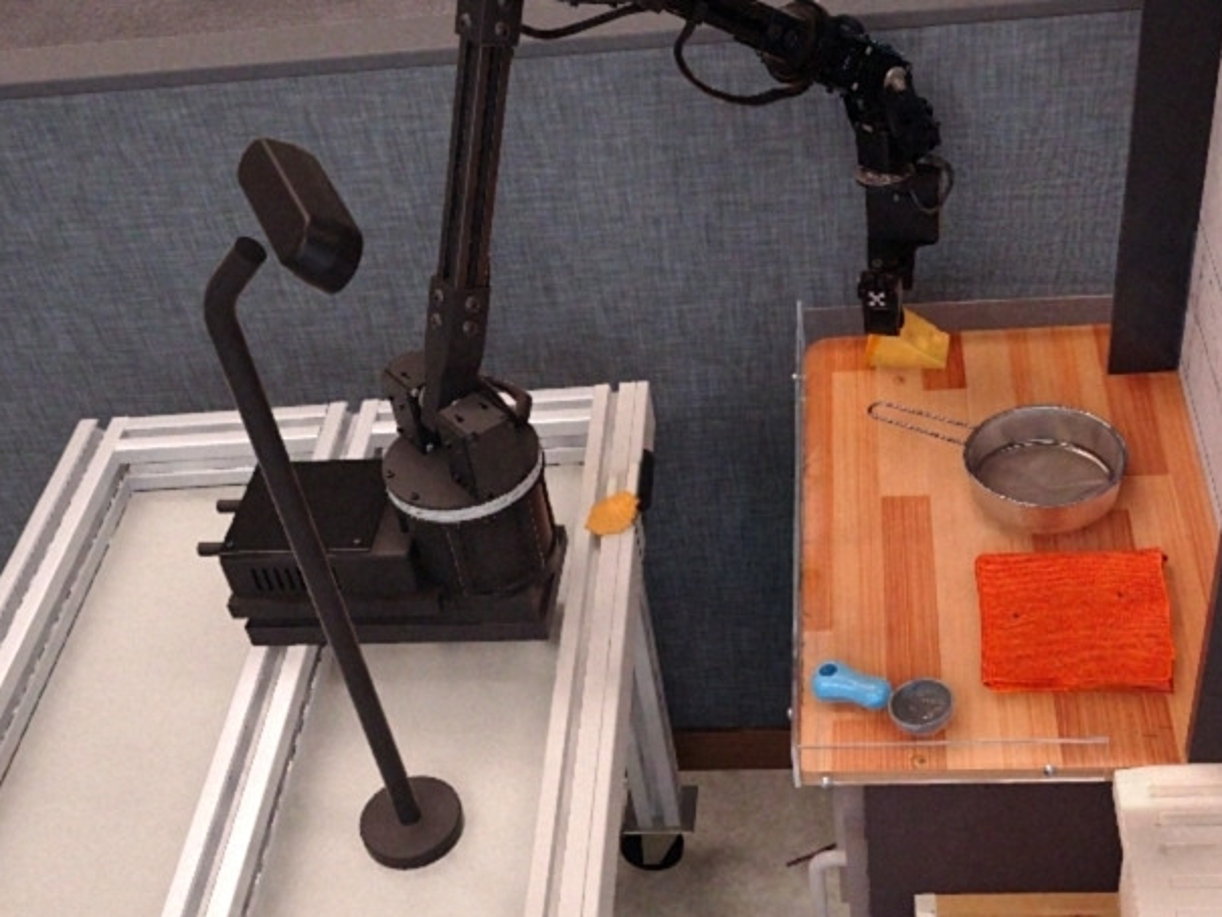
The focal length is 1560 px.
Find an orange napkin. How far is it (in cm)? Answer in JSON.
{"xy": [1040, 626], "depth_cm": 89.6}
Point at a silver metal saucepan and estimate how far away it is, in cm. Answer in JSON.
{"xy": [1069, 482], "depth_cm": 99.0}
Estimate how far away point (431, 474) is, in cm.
90.2
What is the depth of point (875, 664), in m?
0.899
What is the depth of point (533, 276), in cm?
119.1
